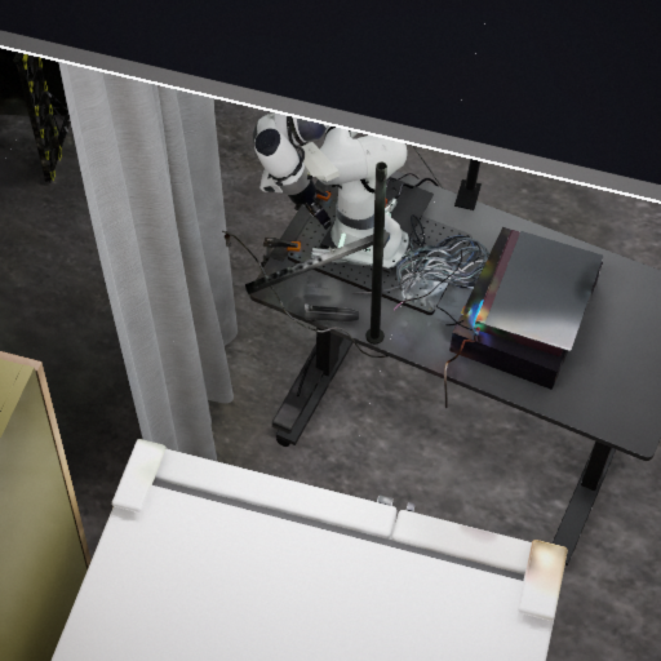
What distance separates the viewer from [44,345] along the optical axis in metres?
4.876

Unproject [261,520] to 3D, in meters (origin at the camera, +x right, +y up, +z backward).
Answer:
(-0.129, -0.355, -2.685)

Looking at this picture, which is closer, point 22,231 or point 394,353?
point 394,353

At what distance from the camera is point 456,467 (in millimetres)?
4680

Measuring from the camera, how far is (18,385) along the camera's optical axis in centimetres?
227.7

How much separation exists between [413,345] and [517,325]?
0.300m

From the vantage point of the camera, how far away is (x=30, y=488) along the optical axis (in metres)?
2.431

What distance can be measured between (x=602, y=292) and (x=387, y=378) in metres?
1.000

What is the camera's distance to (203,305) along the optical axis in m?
4.263

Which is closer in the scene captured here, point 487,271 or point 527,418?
point 487,271

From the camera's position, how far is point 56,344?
4881 mm

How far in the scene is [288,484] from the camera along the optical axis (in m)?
2.721

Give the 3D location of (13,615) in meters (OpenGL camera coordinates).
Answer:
(-0.553, -0.496, -2.512)

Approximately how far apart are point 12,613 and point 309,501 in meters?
0.576

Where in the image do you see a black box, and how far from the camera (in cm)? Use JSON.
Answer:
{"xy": [510, 360], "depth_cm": 387.9}

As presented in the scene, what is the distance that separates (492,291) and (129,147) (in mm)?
1109

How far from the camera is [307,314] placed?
156.86 inches

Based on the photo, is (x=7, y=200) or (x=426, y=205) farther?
(x=7, y=200)
